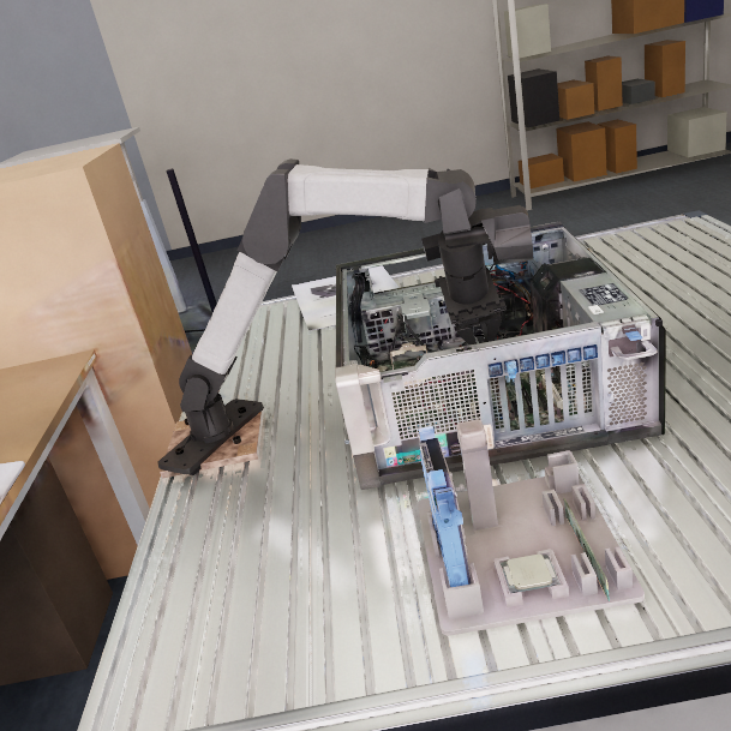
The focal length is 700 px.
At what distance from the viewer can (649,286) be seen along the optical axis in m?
1.375

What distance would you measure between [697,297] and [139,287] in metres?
1.379

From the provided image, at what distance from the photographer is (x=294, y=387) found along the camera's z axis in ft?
4.207

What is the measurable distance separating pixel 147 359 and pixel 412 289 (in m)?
0.907

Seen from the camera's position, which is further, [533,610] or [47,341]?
[47,341]

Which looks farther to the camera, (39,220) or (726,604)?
(39,220)

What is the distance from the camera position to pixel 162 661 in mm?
761

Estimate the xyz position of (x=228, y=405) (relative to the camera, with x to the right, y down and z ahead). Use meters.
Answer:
(-0.238, 0.069, 1.220)

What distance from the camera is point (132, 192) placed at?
6.659 feet

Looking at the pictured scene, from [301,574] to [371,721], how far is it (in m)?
0.224

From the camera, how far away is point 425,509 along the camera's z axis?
0.893 meters

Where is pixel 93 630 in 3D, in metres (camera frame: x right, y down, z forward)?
(-0.763, 0.743, 1.957)

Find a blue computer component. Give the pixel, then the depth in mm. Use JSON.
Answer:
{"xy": [454, 545], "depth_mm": 698}

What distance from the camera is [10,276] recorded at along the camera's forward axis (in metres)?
1.772

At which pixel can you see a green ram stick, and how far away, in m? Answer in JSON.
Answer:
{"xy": [585, 545], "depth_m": 0.760}

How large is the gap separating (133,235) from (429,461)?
4.909 ft

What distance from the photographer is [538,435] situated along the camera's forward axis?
969mm

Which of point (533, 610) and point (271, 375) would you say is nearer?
point (533, 610)

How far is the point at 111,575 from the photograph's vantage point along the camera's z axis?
219.1 centimetres

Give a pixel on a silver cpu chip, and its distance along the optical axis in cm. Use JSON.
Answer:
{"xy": [516, 579], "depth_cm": 74.0}
